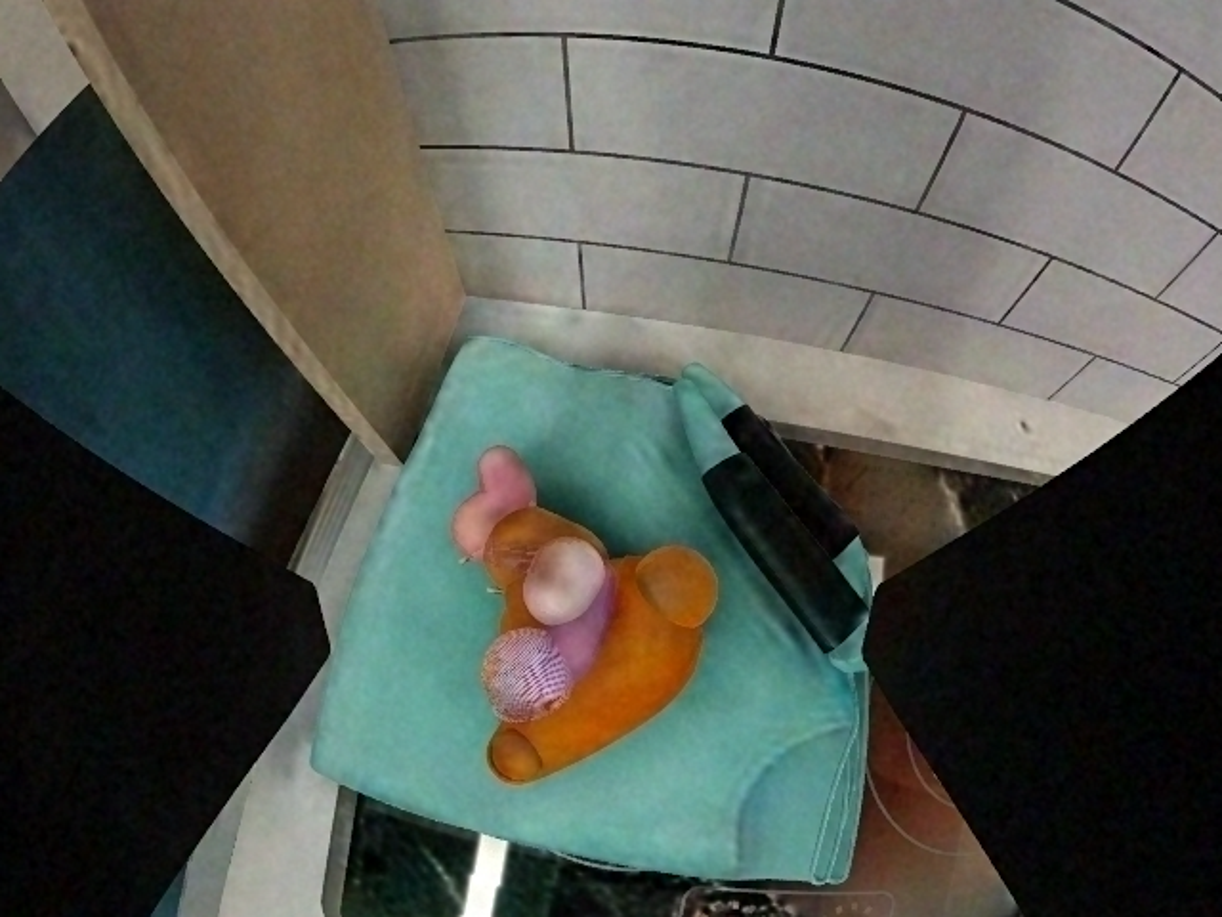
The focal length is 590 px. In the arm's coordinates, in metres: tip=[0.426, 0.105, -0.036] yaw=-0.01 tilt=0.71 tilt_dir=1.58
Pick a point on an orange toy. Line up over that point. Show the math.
Orange toy: at (615, 629)
Where the gripper would land: (601, 655)
Error right in the picture ≈ 0.003 m
Error up in the picture ≈ 0.006 m
Picture right, in the arm's axes = (cos(yaw), sin(yaw)) = (cos(-0.01), sin(-0.01)) = (1.000, -0.010)
Picture up, in the arm's axes = (-sin(yaw), cos(yaw)) = (0.010, 1.000)
Move = error right × picture right + error up × picture up = 0.003 × (1.000, -0.010) + 0.006 × (0.010, 1.000) = (0.003, 0.006) m
New position = tip + move = (0.426, 0.105) + (0.003, 0.006) = (0.429, 0.111) m
Length of the move = √(0.003² + 0.006²) = 0.007 m
Lined up before the move (within 0.02 m)? 0.007 < 0.02, so yes
